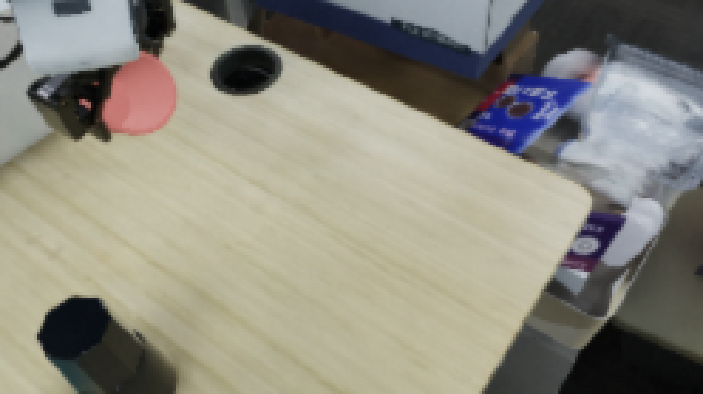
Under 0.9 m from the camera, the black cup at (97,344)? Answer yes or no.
Yes.
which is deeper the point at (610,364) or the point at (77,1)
The farther one is the point at (610,364).
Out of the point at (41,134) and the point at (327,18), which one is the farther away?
the point at (327,18)
